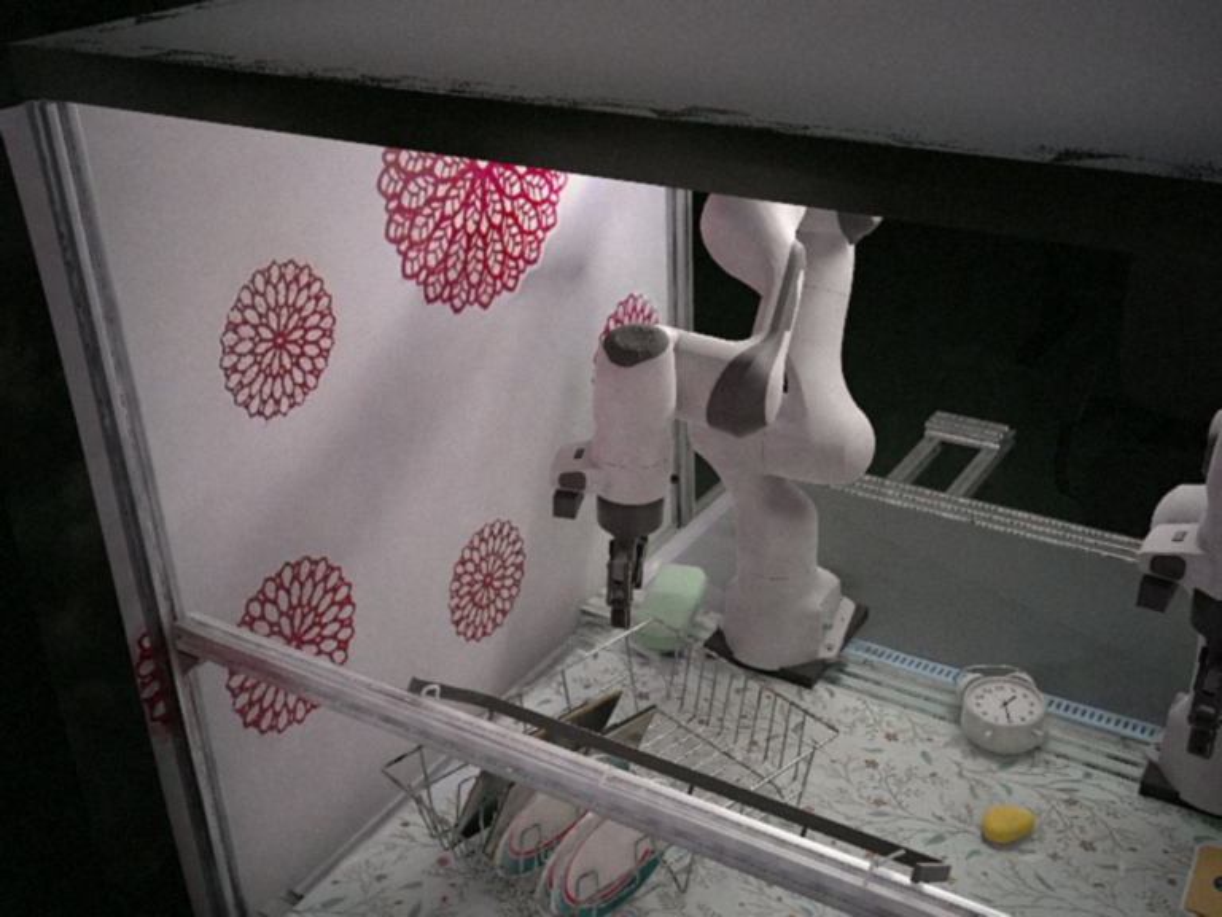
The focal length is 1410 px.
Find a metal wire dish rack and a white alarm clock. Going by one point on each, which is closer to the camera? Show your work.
Metal wire dish rack: at (597, 893), depth: about 146.3 cm
White alarm clock: at (1017, 717), depth: about 181.1 cm
Compare the depths: 146.3 < 181.1
Answer: metal wire dish rack
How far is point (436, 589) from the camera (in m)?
1.834
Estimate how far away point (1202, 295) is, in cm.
301.4
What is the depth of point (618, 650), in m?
2.049
